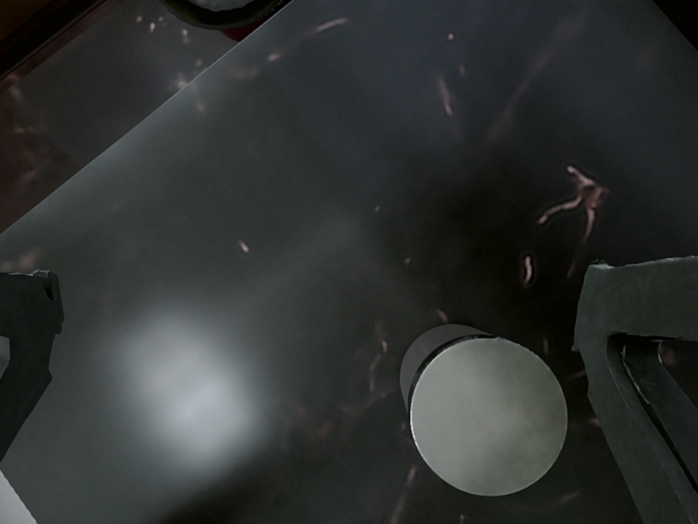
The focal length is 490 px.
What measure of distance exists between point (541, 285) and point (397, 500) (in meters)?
0.19

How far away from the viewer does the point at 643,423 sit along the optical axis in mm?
66

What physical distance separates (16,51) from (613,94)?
1.27 meters

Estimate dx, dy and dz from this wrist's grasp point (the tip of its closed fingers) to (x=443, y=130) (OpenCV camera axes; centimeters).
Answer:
(7.7, -10.7, 28.5)

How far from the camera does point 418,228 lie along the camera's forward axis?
0.37 meters

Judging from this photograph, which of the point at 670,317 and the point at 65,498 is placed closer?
the point at 670,317

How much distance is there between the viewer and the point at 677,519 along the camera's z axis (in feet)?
0.19

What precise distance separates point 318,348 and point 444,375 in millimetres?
137

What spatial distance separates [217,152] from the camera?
0.38 meters

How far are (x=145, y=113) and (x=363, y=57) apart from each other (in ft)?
3.04

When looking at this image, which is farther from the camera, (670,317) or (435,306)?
(435,306)

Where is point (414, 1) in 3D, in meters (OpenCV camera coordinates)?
(0.050, -0.200, 0.378)

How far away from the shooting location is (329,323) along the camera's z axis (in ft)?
1.20

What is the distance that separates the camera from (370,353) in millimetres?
364

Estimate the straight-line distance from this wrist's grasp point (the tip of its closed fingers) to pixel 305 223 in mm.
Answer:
290

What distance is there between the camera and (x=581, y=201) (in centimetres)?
36.2

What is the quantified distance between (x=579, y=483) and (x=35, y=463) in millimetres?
401

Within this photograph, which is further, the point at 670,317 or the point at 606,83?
the point at 606,83

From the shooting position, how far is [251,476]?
363 mm

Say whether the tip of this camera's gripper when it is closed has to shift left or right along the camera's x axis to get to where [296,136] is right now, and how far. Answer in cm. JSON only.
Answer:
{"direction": "left", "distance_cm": 3.5}

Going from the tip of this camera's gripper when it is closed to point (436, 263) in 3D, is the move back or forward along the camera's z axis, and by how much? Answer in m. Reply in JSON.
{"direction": "forward", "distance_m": 0.280}

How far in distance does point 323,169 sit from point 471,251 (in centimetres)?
12.7

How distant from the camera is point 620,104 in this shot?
0.36 meters

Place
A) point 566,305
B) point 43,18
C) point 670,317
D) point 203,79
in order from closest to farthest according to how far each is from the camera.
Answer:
point 670,317 < point 566,305 < point 203,79 < point 43,18

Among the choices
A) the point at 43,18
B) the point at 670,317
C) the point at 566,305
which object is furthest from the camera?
the point at 43,18

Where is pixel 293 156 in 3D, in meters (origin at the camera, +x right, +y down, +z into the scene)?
(-0.042, -0.081, 0.376)

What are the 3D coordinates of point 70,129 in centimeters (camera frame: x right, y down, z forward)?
(-65.0, -30.9, 115.2)
